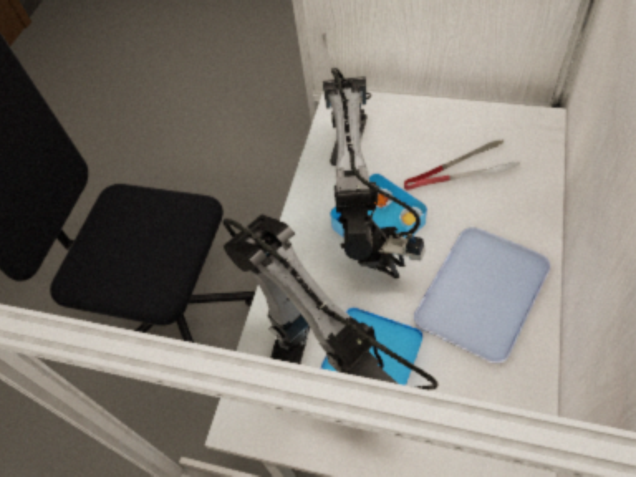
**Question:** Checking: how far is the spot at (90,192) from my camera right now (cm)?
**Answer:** 267 centimeters.

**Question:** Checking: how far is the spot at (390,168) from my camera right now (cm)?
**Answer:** 161 centimeters.

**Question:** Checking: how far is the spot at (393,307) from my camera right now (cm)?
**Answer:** 138 centimeters.

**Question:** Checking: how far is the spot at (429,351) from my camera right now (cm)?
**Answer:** 131 centimeters.

